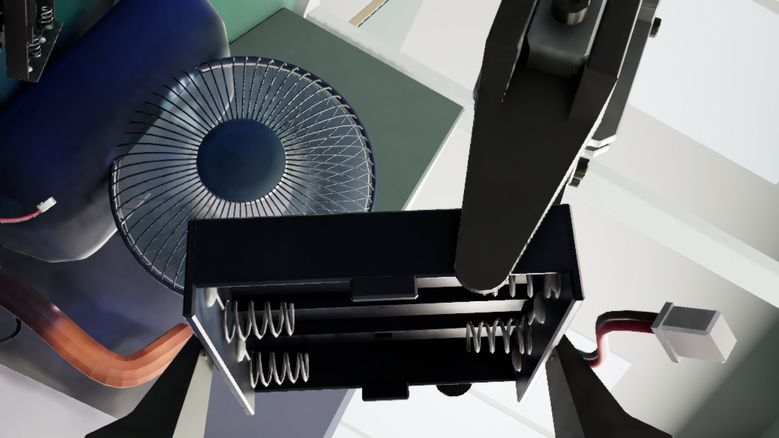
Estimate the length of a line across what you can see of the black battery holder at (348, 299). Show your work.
Actual span ≈ 5.8 cm
Opposite edges: (184, 318), (582, 302)
Apparent span = √((582 − 184)² + (318 − 302)²) = 398 px
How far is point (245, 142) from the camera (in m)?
0.581
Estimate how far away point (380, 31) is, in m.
1.970
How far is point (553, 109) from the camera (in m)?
0.133
